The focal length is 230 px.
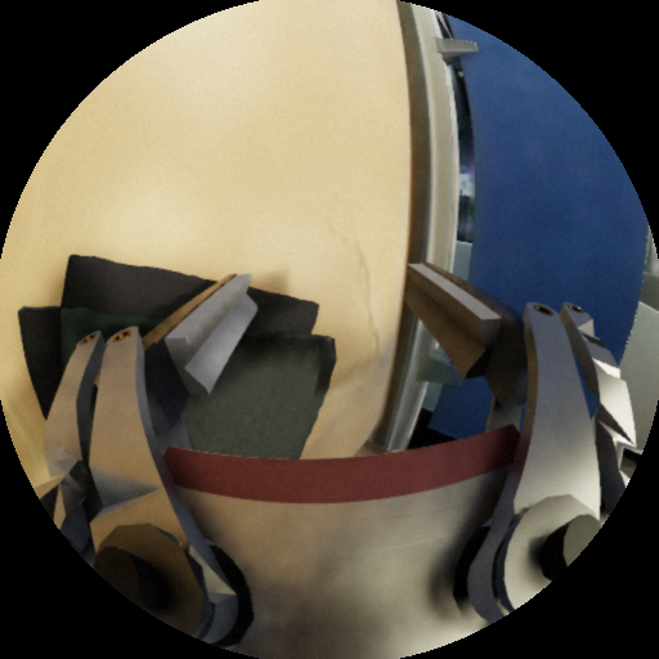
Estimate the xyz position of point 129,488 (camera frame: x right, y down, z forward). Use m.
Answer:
(-0.019, 0.015, 0.012)

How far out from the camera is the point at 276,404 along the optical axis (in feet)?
0.429

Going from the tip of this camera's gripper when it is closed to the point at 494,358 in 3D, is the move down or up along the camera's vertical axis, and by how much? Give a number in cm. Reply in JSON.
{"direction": "down", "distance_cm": 3.4}

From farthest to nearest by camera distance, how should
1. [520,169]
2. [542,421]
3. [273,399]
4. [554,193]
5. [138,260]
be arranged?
[520,169], [554,193], [273,399], [138,260], [542,421]

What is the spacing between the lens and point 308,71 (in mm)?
102

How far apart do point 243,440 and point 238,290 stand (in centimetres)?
8.6

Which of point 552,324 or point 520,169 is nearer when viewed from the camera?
point 552,324

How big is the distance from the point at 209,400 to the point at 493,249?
1.175ft

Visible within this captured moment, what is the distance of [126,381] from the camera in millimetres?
26

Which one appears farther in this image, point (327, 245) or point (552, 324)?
point (327, 245)

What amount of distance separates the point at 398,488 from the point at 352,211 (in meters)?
0.218

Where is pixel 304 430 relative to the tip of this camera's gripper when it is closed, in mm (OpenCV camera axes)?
(-18, 100, 39)

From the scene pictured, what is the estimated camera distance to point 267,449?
0.437ft

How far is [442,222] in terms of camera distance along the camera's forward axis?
277 mm

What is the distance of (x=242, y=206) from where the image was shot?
0.119 meters

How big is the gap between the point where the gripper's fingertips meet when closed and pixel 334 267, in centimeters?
8.6

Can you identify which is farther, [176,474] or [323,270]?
[323,270]

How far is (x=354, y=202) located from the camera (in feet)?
0.641

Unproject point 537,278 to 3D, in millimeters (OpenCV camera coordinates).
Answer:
(283, -69, 221)

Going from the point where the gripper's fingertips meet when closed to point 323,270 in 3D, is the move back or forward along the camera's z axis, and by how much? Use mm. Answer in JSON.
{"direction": "forward", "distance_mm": 72}

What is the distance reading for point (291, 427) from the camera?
0.480 feet

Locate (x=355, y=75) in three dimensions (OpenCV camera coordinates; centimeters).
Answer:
(2.7, -26.3, 13.4)

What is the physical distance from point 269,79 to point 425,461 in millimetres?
203

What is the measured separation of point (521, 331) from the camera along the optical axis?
4.2cm

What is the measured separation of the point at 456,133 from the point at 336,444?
1.756 ft

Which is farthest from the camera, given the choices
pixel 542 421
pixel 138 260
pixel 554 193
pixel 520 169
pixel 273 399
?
pixel 520 169

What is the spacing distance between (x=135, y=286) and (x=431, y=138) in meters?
0.378
